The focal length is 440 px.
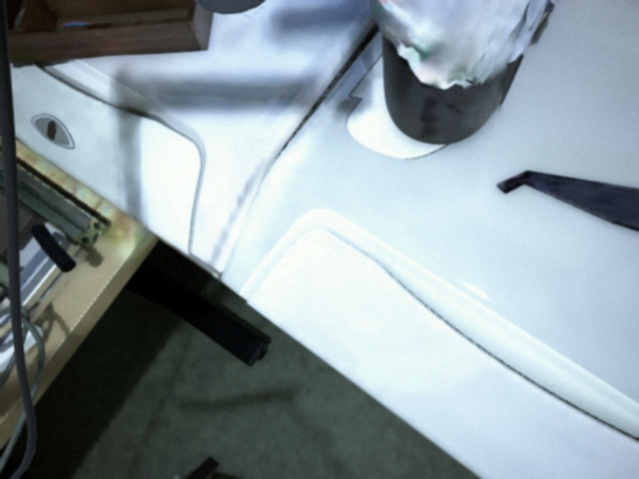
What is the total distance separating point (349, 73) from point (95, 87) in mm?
361

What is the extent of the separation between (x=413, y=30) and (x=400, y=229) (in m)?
0.197

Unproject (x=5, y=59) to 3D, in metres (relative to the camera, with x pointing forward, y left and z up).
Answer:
(0.141, 0.101, 0.058)

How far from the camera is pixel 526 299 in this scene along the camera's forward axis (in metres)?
0.417

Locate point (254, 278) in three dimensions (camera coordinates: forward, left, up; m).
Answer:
(0.534, 0.080, -0.048)

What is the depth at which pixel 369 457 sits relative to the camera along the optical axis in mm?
1238

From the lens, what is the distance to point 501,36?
0.332 metres

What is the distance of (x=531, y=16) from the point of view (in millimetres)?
327

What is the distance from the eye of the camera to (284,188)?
19.89 inches

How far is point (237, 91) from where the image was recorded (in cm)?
55.2

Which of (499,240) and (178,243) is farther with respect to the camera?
(178,243)

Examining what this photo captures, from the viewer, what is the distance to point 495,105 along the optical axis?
0.459 metres

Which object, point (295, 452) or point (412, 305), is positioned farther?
point (295, 452)

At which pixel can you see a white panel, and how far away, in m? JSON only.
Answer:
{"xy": [88, 133], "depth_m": 0.617}

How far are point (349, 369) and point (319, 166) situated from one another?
23.3 cm

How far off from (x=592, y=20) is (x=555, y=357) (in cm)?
39.2

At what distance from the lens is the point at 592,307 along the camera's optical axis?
15.98 inches

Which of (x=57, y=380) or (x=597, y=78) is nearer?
(x=597, y=78)

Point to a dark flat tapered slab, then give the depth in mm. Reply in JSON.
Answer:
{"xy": [600, 200], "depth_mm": 435}
